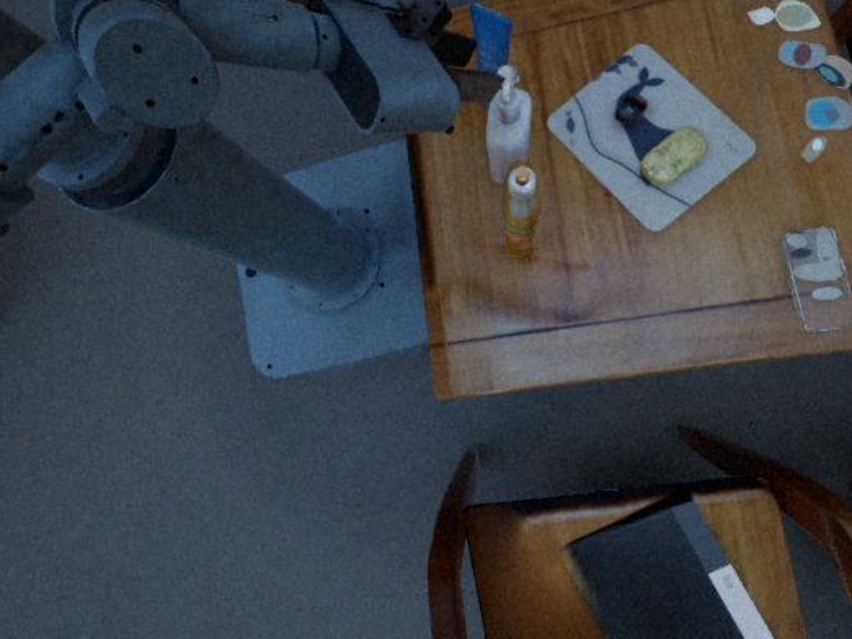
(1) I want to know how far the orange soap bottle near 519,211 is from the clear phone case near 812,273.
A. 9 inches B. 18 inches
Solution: B.
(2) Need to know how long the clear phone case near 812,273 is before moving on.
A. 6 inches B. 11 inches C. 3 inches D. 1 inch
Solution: A.
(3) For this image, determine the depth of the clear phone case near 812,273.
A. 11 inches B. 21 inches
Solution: B.
